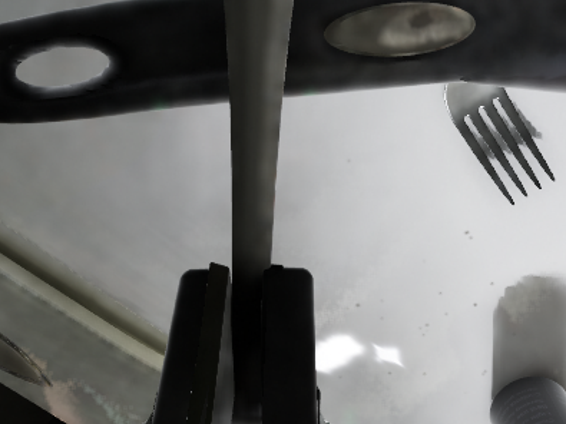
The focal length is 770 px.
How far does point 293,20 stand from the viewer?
0.146m

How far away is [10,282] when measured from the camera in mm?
376

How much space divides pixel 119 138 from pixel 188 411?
0.255 metres

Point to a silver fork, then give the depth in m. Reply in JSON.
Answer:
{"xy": [463, 93], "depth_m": 0.324}

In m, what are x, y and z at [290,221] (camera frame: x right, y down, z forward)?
(0.003, 0.004, 0.345)

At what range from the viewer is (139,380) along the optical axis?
1.316 ft

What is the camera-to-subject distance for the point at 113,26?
14.3 cm

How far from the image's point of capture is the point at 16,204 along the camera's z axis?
341mm

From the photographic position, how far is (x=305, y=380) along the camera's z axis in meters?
0.093

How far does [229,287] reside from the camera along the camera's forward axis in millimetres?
111

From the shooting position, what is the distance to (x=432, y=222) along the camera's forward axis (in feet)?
1.134

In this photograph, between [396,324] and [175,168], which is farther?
[396,324]

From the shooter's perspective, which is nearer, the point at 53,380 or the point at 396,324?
the point at 396,324

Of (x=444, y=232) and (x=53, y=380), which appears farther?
(x=53, y=380)

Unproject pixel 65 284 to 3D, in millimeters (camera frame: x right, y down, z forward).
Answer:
(-111, 37, 391)

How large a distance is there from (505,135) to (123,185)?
167 millimetres

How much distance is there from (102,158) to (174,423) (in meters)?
0.258
